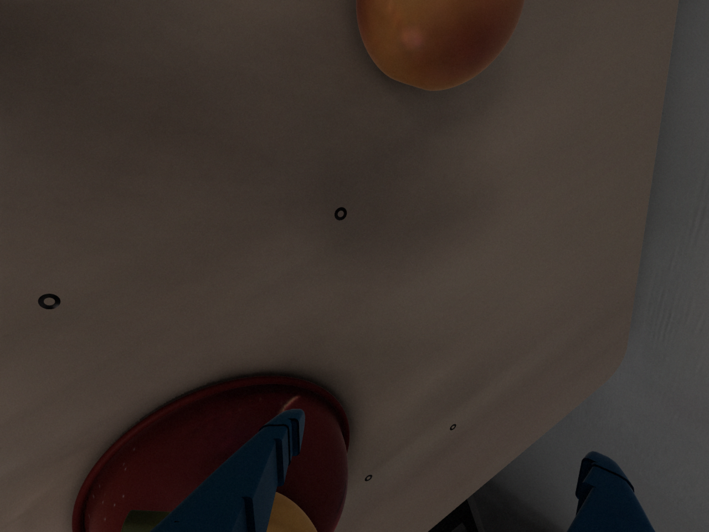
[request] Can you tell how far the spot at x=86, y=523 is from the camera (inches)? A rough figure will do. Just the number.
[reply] 8
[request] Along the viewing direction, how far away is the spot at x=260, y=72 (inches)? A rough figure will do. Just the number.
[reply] 6
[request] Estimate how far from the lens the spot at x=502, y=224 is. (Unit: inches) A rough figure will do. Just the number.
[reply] 10
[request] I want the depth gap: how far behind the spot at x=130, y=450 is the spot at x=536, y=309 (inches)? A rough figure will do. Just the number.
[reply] 5
